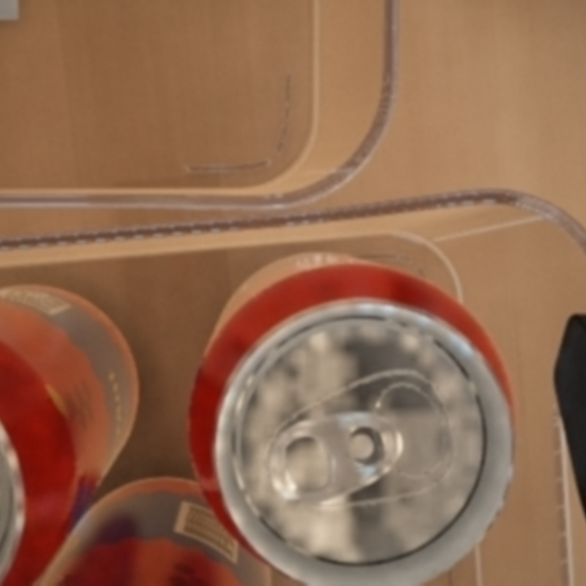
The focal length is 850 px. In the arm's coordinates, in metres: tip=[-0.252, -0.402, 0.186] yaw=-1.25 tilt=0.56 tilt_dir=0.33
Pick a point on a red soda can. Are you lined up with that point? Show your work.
Red soda can: at (305, 378)
Going straight down, the gripper lands at: (237, 274)
Error right in the picture ≈ 0.015 m
Error up in the picture ≈ -0.013 m
Picture right, in the arm's axes = (cos(yaw), sin(yaw)) = (cos(-1.25), sin(-1.25)) = (0.315, -0.949)
Picture up, in the arm's axes = (-sin(yaw), cos(yaw)) = (0.949, 0.315)
Move = error right × picture right + error up × picture up = 0.015 × (0.315, -0.949) + (-0.013) × (0.949, 0.315) = (-0.008, -0.018) m
Target = tip + move = (-0.252, -0.402) + (-0.008, -0.018) = (-0.260, -0.420) m
Distance to move = √((-0.008)² + (-0.018)²) = 0.01970 m
Lined up (within 0.02 m)? 0.01970 < 0.02, so yes
